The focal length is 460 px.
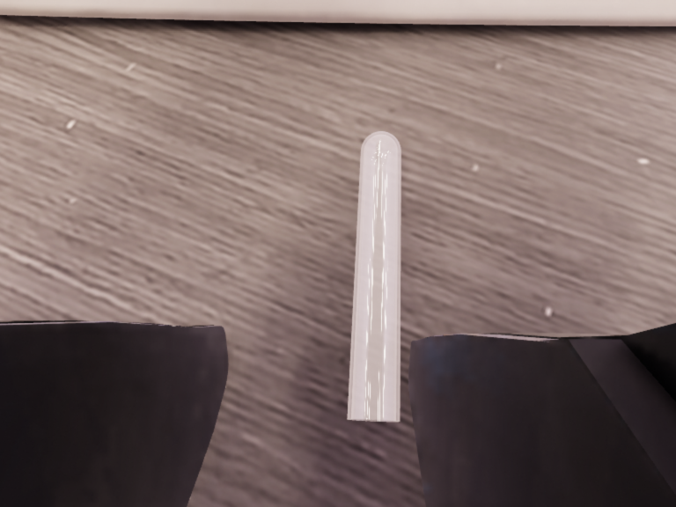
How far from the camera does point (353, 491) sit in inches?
4.09

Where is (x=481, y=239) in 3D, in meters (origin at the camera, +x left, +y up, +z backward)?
(-0.040, 0.004, -0.125)

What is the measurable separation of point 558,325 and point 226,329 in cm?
8.6

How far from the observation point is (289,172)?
0.136 meters

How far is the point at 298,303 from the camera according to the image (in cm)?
12.1

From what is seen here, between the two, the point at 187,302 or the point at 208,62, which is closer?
the point at 187,302

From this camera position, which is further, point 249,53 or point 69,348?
point 249,53

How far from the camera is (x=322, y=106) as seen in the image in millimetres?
145

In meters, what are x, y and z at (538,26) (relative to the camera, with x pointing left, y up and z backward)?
(-0.069, 0.078, -0.154)

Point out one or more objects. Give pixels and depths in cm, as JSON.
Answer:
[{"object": "uncapped clear test tube", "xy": [373, 397], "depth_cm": 9.9}]

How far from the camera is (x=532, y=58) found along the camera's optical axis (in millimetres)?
149

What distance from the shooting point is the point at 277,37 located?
0.515ft

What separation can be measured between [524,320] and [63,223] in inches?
5.14

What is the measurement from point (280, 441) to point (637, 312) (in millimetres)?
97

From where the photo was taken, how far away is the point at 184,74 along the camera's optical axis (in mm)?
153

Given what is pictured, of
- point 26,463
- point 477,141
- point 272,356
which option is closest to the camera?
point 26,463

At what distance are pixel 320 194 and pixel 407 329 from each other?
0.152 feet

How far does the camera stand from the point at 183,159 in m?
0.140
